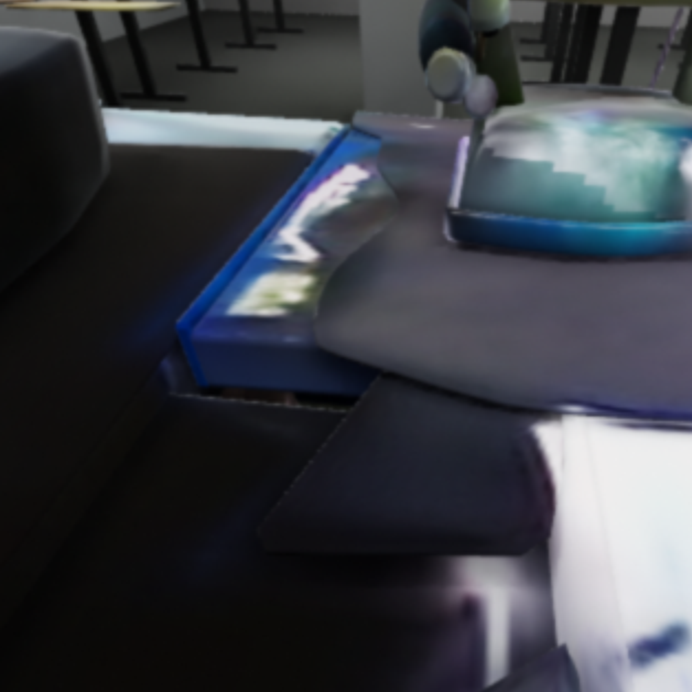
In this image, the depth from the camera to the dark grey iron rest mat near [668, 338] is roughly 21cm.
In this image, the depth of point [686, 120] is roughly 26cm.
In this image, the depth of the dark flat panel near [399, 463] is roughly 17cm.
